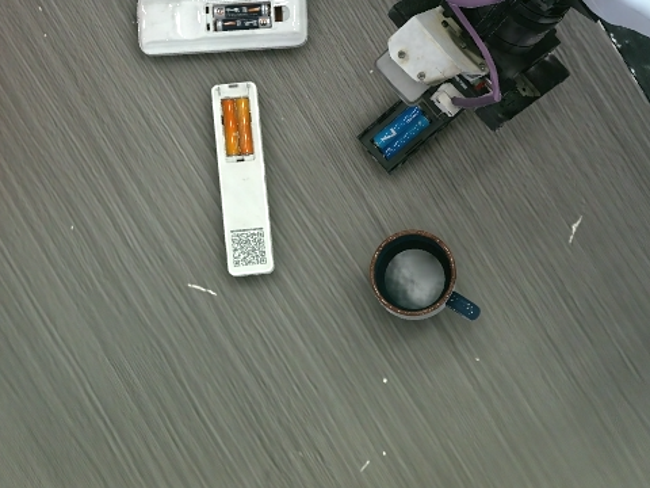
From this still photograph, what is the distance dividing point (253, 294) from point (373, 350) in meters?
0.103

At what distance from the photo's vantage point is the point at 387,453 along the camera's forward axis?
185.2cm

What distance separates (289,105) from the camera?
1.877 m

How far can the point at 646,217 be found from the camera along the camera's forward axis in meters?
1.855

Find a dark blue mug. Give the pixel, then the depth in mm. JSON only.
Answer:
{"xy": [396, 274], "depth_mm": 1857}

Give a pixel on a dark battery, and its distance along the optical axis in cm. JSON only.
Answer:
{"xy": [251, 22], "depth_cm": 186.2}

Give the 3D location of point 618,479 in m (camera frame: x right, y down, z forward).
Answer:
(0.225, 0.181, 1.841)

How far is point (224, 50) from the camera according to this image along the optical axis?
1871 mm

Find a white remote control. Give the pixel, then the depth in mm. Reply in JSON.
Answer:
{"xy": [239, 217], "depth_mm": 1851}

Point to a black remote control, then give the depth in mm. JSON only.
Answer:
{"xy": [385, 122], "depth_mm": 1859}

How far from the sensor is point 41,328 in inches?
73.79

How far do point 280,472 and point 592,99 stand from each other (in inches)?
14.87

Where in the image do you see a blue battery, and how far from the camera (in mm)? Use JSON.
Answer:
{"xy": [386, 152], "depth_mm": 1856}

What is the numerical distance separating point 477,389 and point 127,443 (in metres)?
0.275

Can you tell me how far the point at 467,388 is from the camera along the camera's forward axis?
6.079 ft

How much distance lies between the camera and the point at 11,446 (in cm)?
186.9

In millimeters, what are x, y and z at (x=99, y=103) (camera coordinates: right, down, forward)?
(-178, -111, 1885)

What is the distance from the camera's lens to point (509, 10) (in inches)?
65.62
